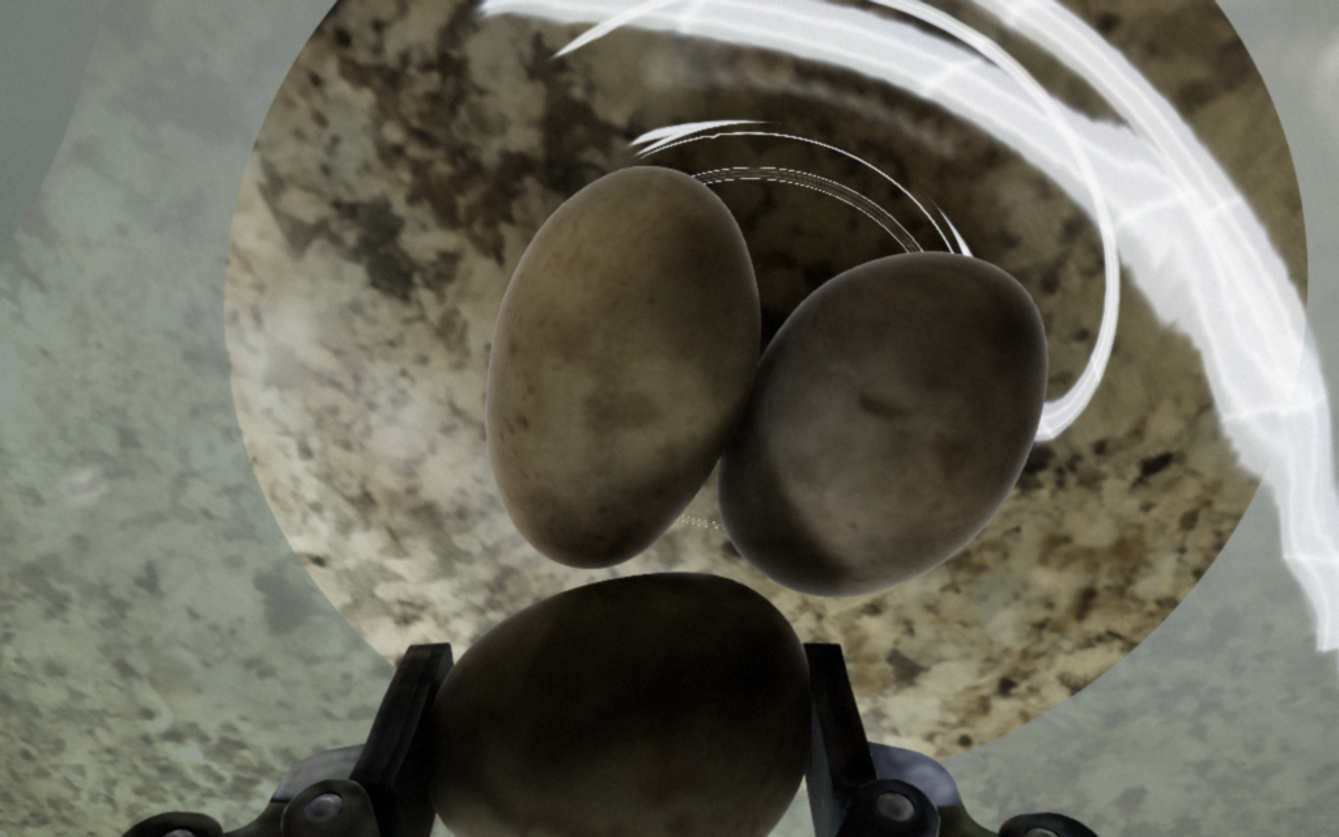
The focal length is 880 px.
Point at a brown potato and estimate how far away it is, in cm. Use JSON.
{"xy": [915, 420], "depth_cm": 14.0}
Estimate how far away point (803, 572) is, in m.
0.166
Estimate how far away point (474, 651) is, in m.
0.151
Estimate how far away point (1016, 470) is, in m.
0.149
